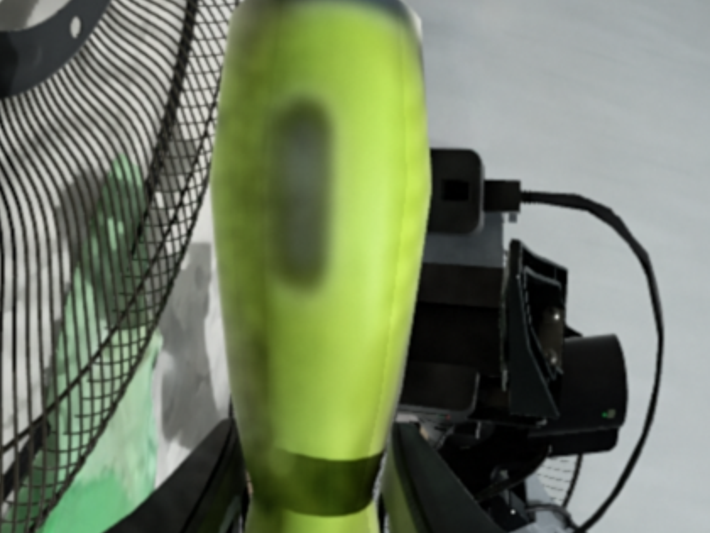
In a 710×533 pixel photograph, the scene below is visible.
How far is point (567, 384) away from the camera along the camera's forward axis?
30.8 centimetres

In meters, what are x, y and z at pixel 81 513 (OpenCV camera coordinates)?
(-0.136, 0.123, 0.255)

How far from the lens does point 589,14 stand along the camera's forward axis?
3.546 ft

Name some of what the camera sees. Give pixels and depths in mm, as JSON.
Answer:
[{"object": "green screwdriver", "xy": [342, 75], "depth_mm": 71}]

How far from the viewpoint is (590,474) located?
866 millimetres

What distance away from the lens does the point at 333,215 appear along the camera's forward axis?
71 millimetres

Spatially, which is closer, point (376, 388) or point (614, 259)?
point (376, 388)

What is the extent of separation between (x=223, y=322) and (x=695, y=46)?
1.33m

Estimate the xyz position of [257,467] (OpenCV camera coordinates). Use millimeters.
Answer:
(-14, 29, 80)

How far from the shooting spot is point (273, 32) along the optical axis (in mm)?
72

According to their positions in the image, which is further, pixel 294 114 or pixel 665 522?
pixel 665 522

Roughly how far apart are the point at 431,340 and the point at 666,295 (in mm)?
848

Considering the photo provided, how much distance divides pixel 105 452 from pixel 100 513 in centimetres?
3.6

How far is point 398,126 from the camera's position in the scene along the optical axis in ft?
0.24

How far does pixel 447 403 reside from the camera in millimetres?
241

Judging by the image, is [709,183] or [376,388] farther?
[709,183]

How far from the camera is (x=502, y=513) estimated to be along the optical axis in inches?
13.64
